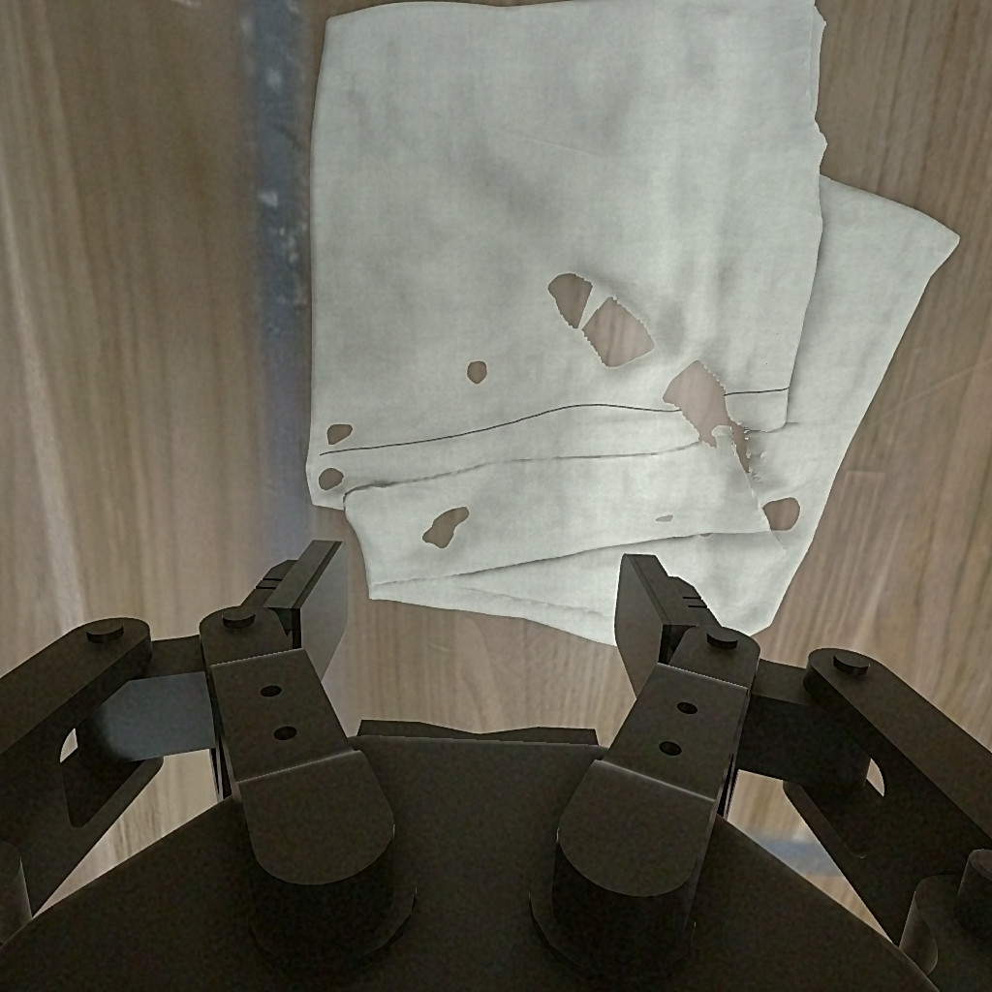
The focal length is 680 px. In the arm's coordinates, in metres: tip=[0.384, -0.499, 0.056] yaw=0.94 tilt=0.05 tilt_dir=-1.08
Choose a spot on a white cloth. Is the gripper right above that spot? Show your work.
White cloth: pixel (655, 195)
Where the gripper would land: (494, 451)
Offset right in the image ~ 0.050 m
Offset up in the image ~ 0.095 m
Image right, in the arm's axes = (cos(yaw), sin(yaw)) = (cos(0.94), sin(0.94)) = (0.590, 0.808)
Image up, in the arm's axes = (-sin(yaw), cos(yaw)) = (-0.808, 0.590)
Move = offset right * image right + offset up * image up = 0.050 * (0.590, 0.808) + 0.095 * (-0.808, 0.590) = (-0.047, 0.096) m
Target = tip + move = (0.384, -0.499) + (-0.047, 0.096) = (0.337, -0.403) m
Distance to move = sqrt((-0.047)**2 + 0.096**2) = 0.107 m
Lined up (within 0.02 m)? 0.107 >= 0.02, so no
